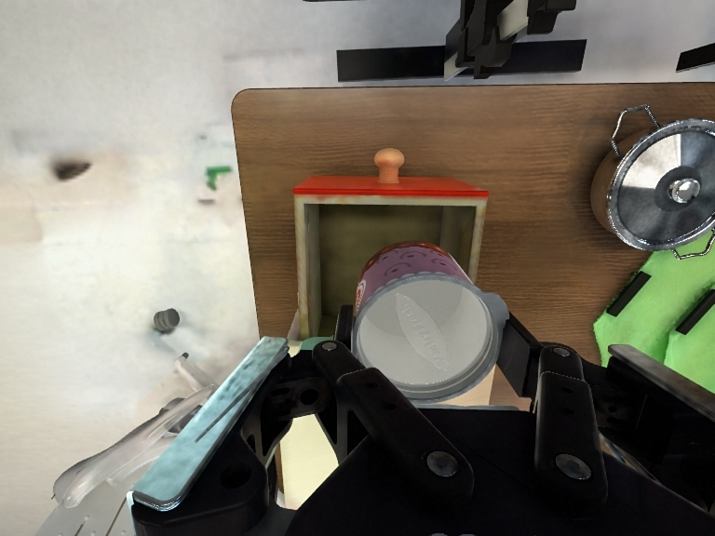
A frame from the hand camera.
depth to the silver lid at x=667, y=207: 26.5cm
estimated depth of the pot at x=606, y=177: 27.3cm
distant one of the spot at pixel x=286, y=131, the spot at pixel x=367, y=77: the spot at pixel x=367, y=77
